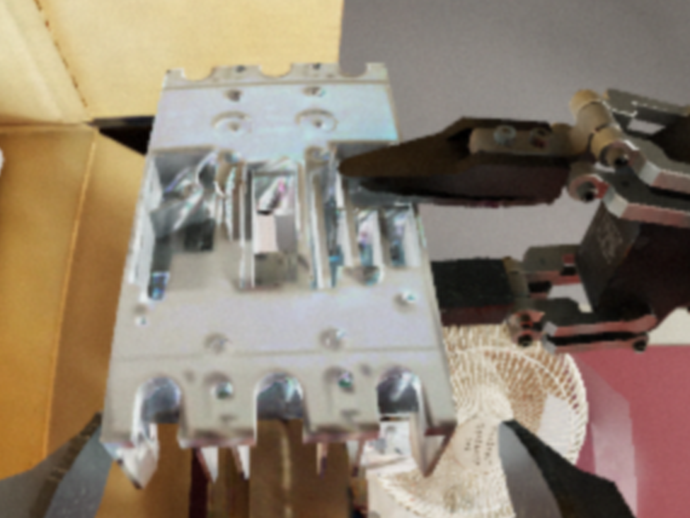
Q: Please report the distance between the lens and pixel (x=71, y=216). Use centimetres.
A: roughly 31.6 cm
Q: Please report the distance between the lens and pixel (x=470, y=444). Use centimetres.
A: roughly 61.1 cm
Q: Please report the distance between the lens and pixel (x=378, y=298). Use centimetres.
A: roughly 14.0 cm
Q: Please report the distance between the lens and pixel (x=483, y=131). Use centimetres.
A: roughly 15.6 cm
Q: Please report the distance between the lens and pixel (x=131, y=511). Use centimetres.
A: roughly 29.6 cm
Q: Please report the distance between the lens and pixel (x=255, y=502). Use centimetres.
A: roughly 31.2 cm
